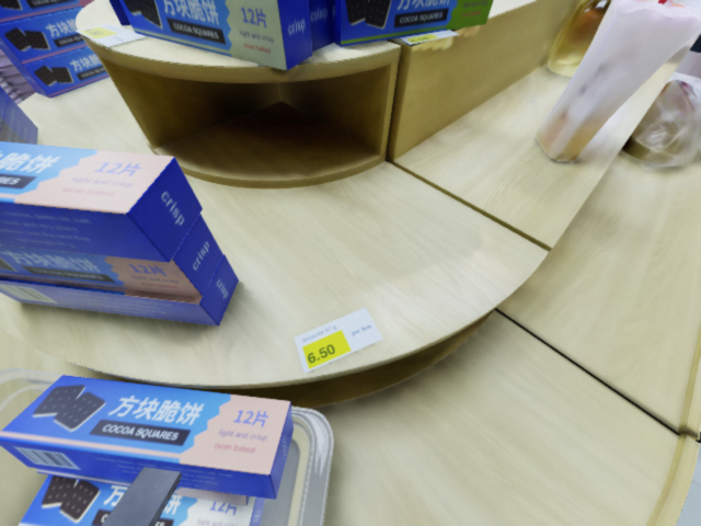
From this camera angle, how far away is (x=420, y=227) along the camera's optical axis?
1.168ft

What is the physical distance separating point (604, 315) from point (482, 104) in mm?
449

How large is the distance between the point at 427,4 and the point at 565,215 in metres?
0.315

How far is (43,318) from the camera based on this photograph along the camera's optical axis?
271 millimetres

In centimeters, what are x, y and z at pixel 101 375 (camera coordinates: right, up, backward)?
(-34.4, -15.5, -38.1)

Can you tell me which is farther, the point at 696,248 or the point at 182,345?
the point at 696,248

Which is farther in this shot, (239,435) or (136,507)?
(239,435)

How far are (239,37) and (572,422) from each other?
1.929ft

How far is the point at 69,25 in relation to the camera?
1.702 feet

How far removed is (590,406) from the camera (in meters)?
0.373

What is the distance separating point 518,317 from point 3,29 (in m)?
0.971

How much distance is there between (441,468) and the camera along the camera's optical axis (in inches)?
12.96

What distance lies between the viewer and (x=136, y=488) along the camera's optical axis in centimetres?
15.7

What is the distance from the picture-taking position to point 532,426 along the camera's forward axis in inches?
14.06

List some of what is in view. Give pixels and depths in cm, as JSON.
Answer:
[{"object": "price tag", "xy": [103, 36], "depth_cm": 30.9}]

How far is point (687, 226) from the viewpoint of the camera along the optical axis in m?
0.585

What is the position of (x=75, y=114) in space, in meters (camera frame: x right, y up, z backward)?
(-0.502, 0.270, -0.504)
